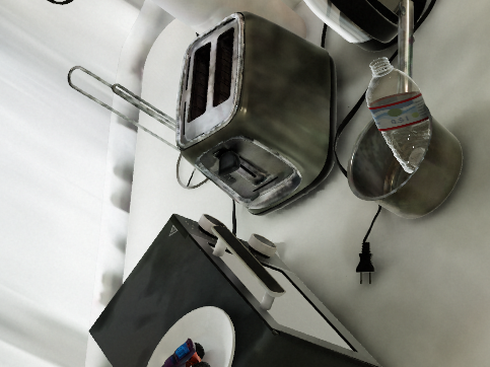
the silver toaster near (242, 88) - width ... 24 cm
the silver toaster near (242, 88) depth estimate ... 253 cm
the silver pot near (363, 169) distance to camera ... 245 cm
